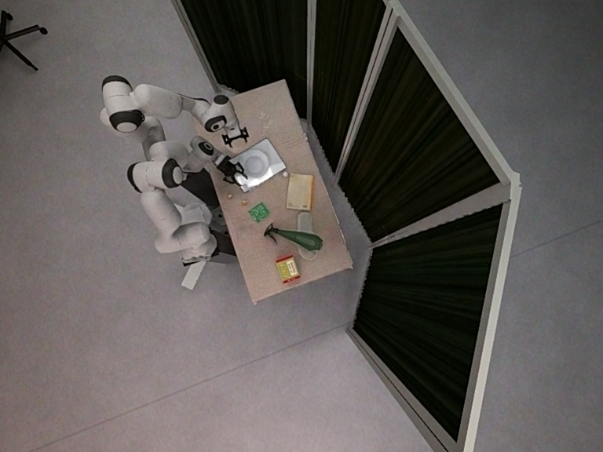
The depth of the whiteboard at (271, 153) is 6.2 ft.
The distance from the cream book at (296, 200) to the spot at pixel (87, 165) is 6.5 ft.
Along the camera's viewing axis, the green spray bottle at (305, 242) is 5.6 ft out.
